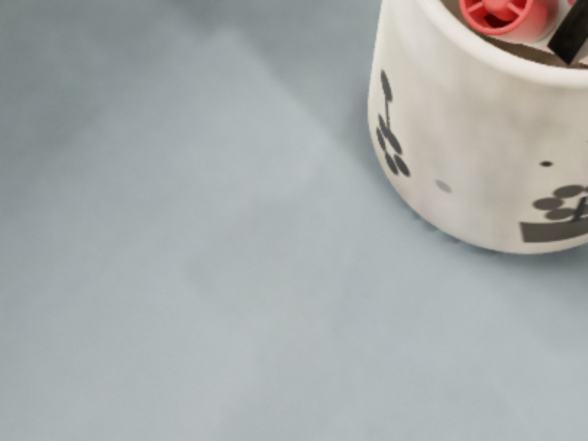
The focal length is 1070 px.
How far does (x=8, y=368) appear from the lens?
0.32 meters

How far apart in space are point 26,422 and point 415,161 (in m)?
0.14

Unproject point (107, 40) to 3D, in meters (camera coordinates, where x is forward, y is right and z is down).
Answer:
(0.364, -0.063, -0.061)

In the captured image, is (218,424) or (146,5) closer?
(218,424)

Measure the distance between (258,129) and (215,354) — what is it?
0.254ft

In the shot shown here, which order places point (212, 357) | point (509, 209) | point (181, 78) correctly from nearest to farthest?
1. point (509, 209)
2. point (212, 357)
3. point (181, 78)

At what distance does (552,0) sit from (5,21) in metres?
0.20

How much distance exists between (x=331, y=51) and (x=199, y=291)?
9.5 centimetres

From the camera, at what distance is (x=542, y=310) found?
324 millimetres

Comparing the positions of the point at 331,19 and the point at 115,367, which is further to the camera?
the point at 331,19

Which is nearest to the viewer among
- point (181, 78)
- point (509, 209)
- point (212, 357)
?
point (509, 209)

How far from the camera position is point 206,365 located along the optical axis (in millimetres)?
320

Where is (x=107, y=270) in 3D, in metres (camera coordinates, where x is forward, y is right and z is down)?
(0.334, -0.058, 0.016)

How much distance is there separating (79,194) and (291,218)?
0.223ft

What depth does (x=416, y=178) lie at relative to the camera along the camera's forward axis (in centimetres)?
31.6

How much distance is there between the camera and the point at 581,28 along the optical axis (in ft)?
0.80

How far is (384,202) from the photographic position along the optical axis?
0.34m

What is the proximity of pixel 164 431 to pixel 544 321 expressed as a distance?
0.389 ft

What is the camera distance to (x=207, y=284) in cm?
33.1

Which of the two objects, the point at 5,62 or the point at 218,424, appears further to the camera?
the point at 5,62

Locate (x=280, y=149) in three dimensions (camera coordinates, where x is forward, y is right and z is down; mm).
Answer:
(349, -4, -23)

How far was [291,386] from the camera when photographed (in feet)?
1.04

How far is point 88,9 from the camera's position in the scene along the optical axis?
1.210 ft
